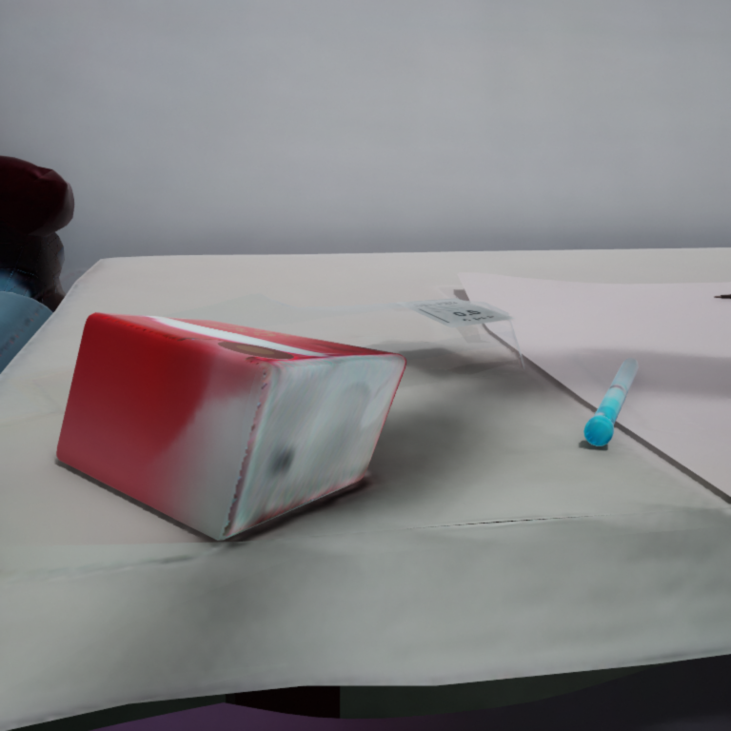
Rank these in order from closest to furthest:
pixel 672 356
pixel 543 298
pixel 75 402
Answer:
pixel 75 402 → pixel 672 356 → pixel 543 298

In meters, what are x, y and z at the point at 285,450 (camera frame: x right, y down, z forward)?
(-0.030, 0.032, 0.334)

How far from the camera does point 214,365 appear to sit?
0.328 metres

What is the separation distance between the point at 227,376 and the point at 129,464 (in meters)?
0.074

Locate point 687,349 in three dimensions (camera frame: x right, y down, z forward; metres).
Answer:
(0.226, -0.011, 0.627)

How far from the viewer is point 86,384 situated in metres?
0.389

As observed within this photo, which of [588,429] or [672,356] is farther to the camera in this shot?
[672,356]

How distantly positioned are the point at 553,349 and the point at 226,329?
0.295 meters

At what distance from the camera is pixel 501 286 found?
84.0 cm

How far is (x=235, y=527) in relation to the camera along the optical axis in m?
0.329

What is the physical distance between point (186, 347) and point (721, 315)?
1.806ft

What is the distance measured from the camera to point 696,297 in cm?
83.3

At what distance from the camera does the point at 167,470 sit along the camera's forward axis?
348 millimetres

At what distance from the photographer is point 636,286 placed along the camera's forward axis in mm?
889

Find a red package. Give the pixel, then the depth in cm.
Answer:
(254, 444), 31.9 cm

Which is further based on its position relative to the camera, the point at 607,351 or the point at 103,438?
the point at 607,351

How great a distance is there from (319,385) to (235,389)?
3.3 centimetres

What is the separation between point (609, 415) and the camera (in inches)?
17.49
